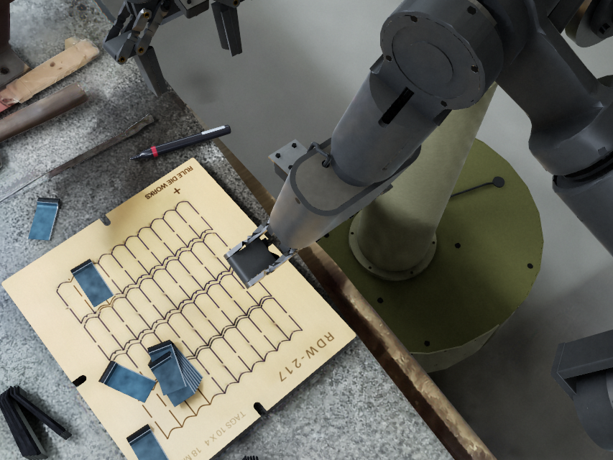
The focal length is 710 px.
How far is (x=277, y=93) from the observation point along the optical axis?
84.84 inches

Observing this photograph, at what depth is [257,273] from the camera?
56.1 cm

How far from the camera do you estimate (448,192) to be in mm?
1246

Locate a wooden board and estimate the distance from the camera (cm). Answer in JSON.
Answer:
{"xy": [203, 304], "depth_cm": 75.5}

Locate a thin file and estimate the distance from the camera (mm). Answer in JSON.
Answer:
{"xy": [132, 129], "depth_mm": 864}

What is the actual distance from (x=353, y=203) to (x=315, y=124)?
1681mm

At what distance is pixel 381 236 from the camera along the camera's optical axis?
1.379 m

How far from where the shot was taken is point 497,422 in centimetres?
171.9

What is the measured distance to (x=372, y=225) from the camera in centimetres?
137.6

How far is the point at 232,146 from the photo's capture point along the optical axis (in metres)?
2.061

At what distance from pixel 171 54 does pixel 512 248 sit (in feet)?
4.087

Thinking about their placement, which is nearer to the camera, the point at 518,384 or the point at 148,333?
the point at 148,333

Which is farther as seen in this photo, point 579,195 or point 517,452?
point 517,452

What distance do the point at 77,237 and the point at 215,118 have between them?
4.463 ft

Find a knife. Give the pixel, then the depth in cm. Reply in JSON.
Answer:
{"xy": [86, 50], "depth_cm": 91.2}

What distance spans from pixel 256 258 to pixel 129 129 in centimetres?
37.5

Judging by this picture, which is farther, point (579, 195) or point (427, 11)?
point (579, 195)

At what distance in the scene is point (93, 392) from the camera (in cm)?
70.8

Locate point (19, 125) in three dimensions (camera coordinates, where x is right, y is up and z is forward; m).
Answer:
(-0.339, 0.124, 0.845)

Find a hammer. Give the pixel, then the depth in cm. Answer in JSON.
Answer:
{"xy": [37, 117], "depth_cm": 85.1}

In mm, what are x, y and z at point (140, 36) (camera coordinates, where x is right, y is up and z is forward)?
(-521, 609, 2238)
